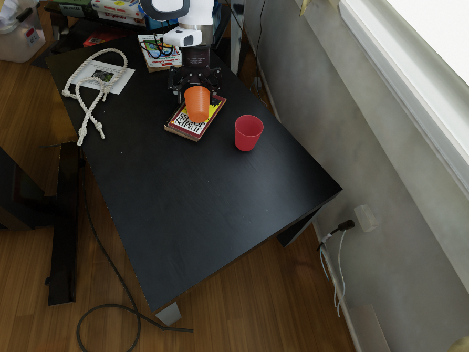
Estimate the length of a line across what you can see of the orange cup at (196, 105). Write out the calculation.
True span ~ 10.3 cm
Endpoints: (196, 86), (196, 122)
Apparent span = 122 - 86 = 36 px
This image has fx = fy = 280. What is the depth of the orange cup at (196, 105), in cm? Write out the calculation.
Distance = focal length * true span / apparent span = 280 * 10.3 / 36 = 80.1 cm
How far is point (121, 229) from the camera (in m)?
0.642
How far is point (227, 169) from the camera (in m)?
0.754
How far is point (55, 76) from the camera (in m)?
0.918
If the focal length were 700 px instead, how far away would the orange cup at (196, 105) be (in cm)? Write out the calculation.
Distance = focal length * true span / apparent span = 700 * 10.3 / 36 = 200.3 cm
